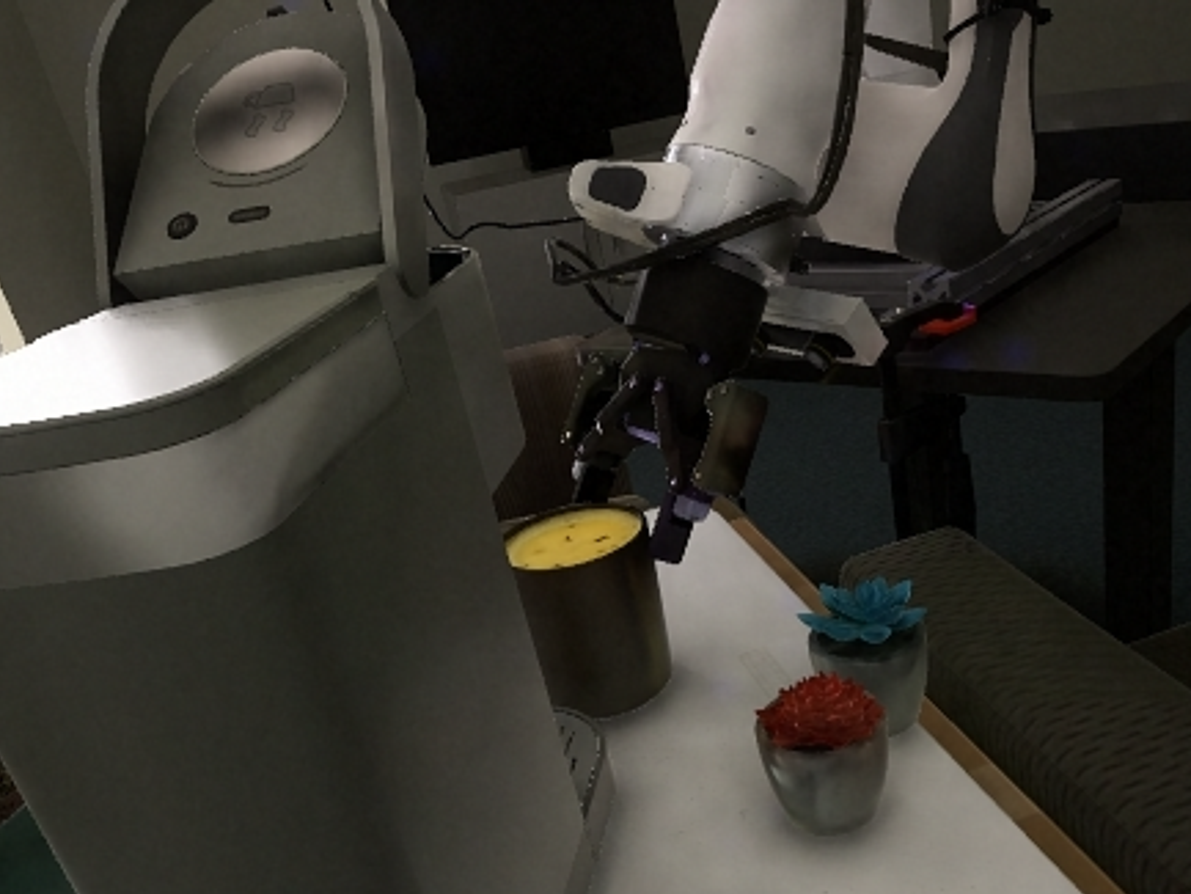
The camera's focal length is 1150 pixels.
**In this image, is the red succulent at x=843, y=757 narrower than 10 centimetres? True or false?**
true

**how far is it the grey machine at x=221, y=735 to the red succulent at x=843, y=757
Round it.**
28 centimetres

